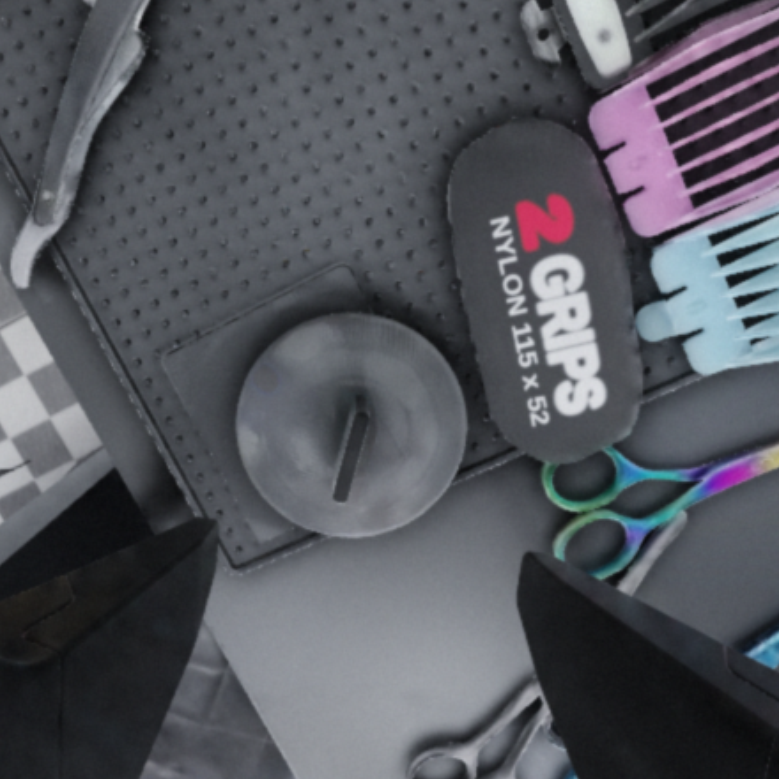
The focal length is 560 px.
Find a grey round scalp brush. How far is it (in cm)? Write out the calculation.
Position in the image: (321, 450)
Opposite edges: (235, 424), (467, 424)
Size in pixels = 467 - 235 = 232 px
Physical size ~ 7.8 cm
Distance from the camera = focal length * physical size / size in pixels = 560 * 7.8 / 232 = 18.8 cm
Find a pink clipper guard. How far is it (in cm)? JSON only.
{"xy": [675, 206], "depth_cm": 17.9}
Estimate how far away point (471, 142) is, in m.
0.186
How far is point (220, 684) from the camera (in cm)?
79.3
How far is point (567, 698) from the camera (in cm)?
8.1
